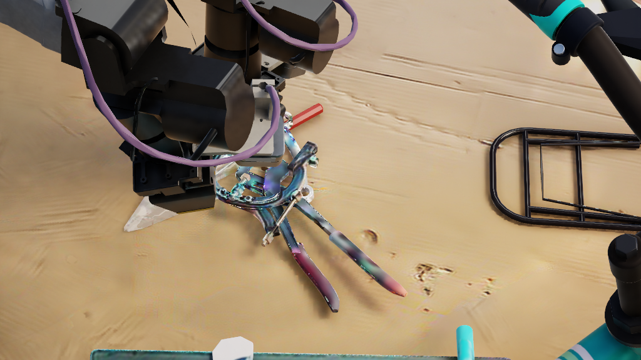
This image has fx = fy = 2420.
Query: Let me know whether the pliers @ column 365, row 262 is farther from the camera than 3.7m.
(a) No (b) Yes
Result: a
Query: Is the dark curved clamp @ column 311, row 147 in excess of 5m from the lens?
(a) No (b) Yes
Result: a
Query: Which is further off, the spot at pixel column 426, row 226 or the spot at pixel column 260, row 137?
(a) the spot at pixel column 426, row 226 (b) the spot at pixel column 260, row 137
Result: a
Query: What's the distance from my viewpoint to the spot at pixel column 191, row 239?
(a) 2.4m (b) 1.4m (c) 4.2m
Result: a
